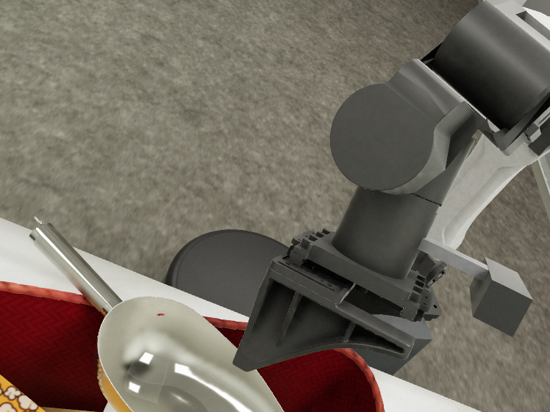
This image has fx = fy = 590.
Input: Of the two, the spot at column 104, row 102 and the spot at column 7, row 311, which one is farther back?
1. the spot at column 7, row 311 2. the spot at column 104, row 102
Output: 2
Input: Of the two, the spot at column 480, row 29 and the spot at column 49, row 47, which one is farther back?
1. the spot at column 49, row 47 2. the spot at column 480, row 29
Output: 1
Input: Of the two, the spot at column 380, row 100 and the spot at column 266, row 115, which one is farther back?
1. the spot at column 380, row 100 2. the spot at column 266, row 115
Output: 2
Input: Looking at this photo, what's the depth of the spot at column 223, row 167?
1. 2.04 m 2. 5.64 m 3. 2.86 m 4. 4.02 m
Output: 1
